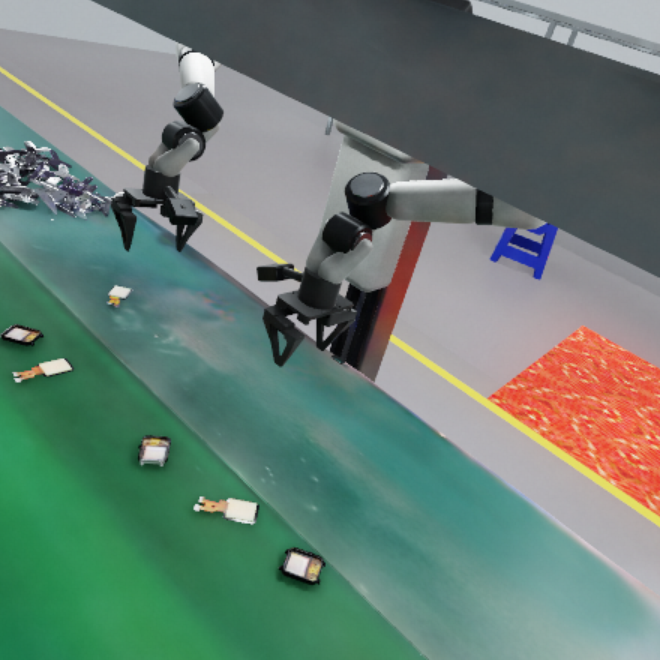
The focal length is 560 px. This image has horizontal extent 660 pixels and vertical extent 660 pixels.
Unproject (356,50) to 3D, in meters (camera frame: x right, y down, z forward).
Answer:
(0.035, -0.371, 0.729)

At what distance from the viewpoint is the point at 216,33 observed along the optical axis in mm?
897

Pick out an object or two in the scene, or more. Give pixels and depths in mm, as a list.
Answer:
- black housing (305,569): 686 mm

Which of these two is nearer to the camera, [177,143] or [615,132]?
[615,132]

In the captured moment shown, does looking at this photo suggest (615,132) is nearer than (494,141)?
Yes

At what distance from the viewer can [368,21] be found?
0.706 metres

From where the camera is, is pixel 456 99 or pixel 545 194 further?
pixel 456 99

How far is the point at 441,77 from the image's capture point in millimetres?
658

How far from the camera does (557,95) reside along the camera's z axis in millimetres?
573

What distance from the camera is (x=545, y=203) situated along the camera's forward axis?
24.07 inches

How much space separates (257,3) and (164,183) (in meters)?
0.319

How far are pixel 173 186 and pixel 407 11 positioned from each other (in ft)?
1.606

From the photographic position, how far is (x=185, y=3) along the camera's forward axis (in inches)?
36.53

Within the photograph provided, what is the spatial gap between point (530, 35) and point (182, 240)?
2.258 ft

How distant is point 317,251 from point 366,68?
251mm

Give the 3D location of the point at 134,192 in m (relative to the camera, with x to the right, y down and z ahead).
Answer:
(-0.325, -0.231, 0.968)

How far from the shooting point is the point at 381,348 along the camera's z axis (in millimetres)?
1405

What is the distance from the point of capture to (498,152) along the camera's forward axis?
63.3cm
